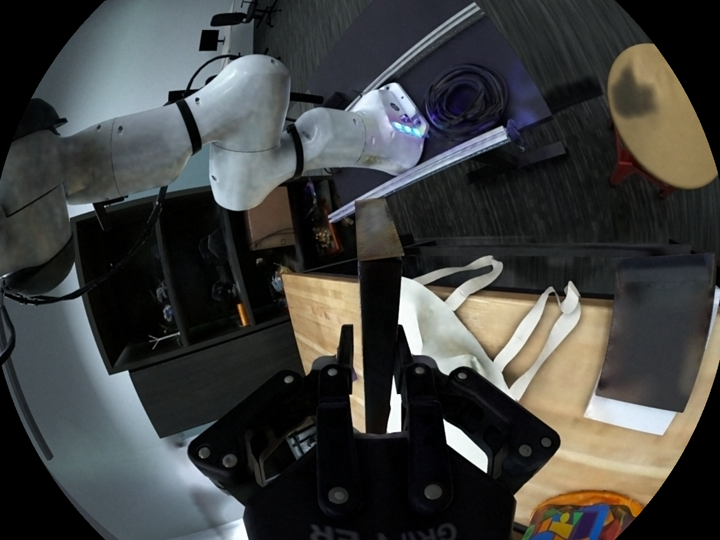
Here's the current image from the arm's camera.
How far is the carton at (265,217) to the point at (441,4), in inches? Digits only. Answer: 48.1
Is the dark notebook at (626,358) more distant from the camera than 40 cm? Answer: No.
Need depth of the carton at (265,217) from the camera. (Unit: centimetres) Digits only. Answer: 128.6
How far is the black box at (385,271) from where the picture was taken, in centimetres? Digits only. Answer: 11.0
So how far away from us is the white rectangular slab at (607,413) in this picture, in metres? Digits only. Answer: 0.193
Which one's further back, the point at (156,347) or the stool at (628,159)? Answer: point at (156,347)
